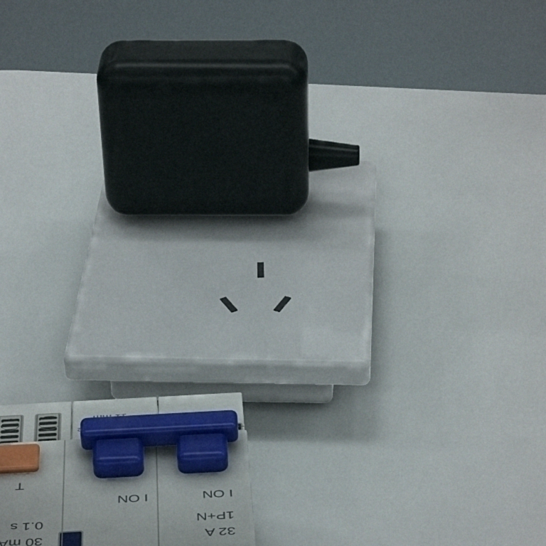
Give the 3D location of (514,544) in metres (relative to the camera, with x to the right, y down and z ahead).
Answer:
(0.058, 0.066, 0.522)

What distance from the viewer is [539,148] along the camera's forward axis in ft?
2.202

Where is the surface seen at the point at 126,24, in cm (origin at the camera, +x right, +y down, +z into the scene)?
(-15.2, -25.9, 225.1)

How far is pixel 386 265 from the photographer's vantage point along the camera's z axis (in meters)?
0.621

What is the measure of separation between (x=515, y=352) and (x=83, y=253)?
13.1 cm

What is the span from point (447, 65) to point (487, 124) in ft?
4.904

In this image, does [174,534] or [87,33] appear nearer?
[174,534]

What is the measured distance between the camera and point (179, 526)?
45.0 cm

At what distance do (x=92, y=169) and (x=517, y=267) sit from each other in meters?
0.138

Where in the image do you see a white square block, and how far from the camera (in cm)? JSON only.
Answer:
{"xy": [193, 253], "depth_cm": 58.8}

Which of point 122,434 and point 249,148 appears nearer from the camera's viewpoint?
point 122,434

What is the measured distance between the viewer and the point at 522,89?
2124 mm

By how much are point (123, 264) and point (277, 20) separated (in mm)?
1687

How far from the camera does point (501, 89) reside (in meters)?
2.124

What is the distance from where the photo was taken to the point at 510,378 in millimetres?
576

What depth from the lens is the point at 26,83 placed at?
71.1 centimetres

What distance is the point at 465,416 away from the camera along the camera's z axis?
22.18 inches

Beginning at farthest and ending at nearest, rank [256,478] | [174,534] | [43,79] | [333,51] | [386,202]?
1. [333,51]
2. [43,79]
3. [386,202]
4. [256,478]
5. [174,534]
